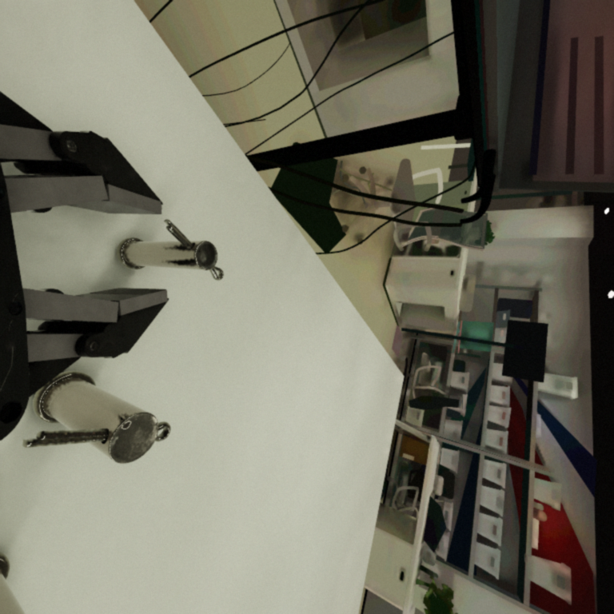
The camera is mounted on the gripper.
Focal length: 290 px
Operator: Tell me how much more distant the silver metal pin located at (133, 248) is than the silver cotter pin located at (55, 438).
Robot: 6 centimetres
Operator: Which is farther away in this picture, pixel (348, 444) or pixel (197, 289)?
Robot: Pixel (348, 444)
Operator: Pixel (8, 301) is less than 3 centimetres from camera, true? (Y/N)
Robot: N
Operator: Say whether pixel (252, 605) is located less than 70 centimetres from the camera that shot this. (Y/N)
Robot: Y
Operator: how far away is pixel (169, 270) from the camera in this shot
Robot: 19 centimetres
Operator: Camera-to-pixel (464, 48) range?
Robot: 18 centimetres
Operator: How far is pixel (605, 50) from where the picture was taken?
Robot: 28 centimetres
